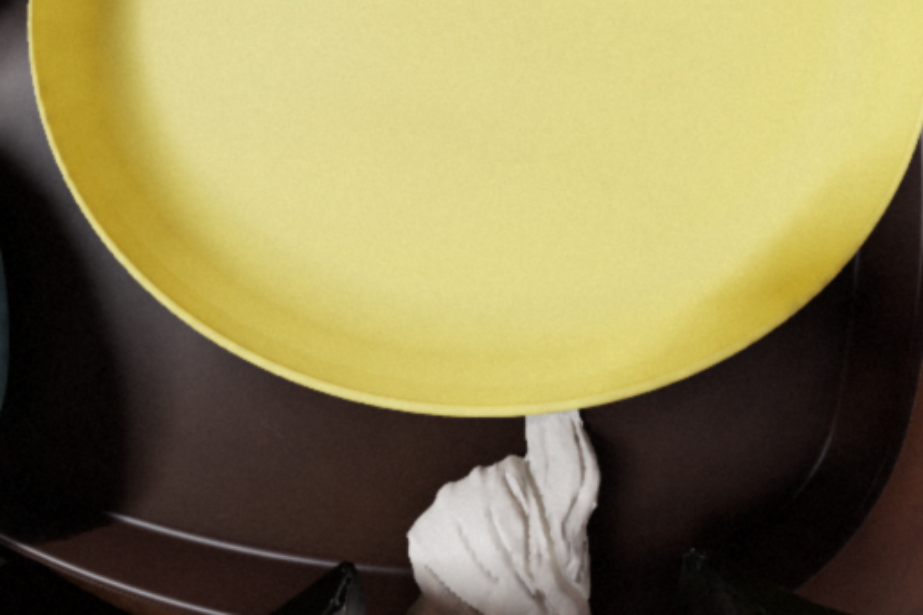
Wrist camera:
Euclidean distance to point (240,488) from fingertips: 2.5 in.
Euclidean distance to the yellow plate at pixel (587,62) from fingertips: 3.9 in.
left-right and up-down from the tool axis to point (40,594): Left: 5.3 in and down: 1.6 in.
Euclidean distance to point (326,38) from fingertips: 4.3 in.
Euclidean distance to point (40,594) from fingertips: 5.6 in.
